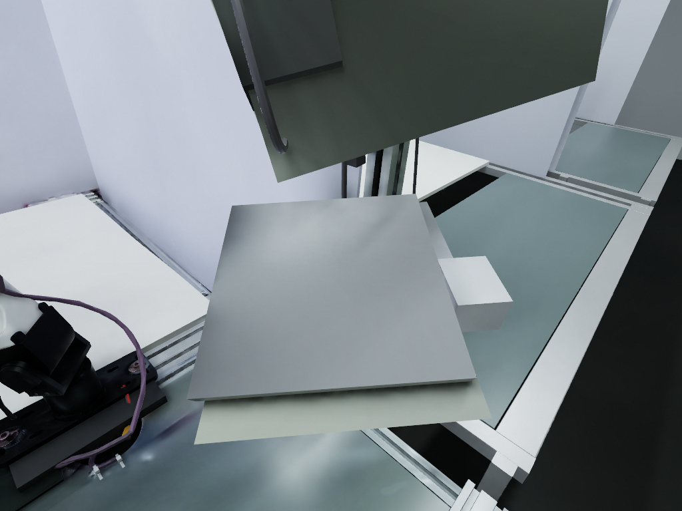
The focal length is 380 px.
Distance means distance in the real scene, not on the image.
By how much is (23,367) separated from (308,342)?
1.461 ft

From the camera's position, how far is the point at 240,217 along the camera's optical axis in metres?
0.255

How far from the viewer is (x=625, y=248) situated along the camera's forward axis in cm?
103.6

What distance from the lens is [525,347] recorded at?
2.307 ft

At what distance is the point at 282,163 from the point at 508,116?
4.784 feet

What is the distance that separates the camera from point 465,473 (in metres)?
1.249

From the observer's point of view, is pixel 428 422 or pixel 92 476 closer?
pixel 428 422

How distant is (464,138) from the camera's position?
1.596m

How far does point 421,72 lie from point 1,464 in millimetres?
636

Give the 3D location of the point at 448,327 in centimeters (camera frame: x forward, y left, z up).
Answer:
(18.8, -5.4, -3.6)

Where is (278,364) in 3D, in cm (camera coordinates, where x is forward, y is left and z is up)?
(17.7, 2.9, -5.2)

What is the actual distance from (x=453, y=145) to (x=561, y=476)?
1.301 meters

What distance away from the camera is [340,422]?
0.546 feet

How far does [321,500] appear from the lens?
1.535 feet

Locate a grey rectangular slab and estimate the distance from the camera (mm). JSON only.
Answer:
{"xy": [364, 257], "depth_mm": 224}

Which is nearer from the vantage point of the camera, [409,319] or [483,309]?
[409,319]

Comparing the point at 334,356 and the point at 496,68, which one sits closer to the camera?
the point at 334,356

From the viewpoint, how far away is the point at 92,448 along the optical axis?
501 mm
